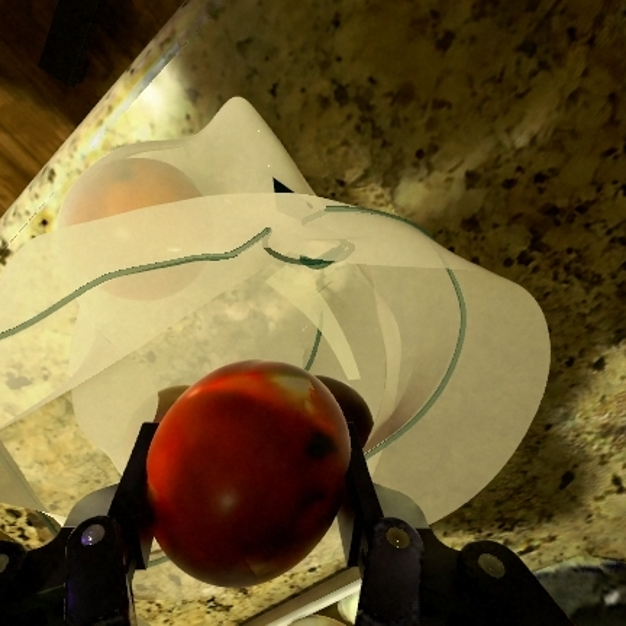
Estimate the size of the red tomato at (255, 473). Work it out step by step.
True size ≈ 5.5 cm
Endpoints: (147, 473), (346, 473)
Apparent size = 346 − 147 = 199 px
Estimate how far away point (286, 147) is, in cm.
19.7
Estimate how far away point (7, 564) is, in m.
0.08
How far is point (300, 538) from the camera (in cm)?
9.6
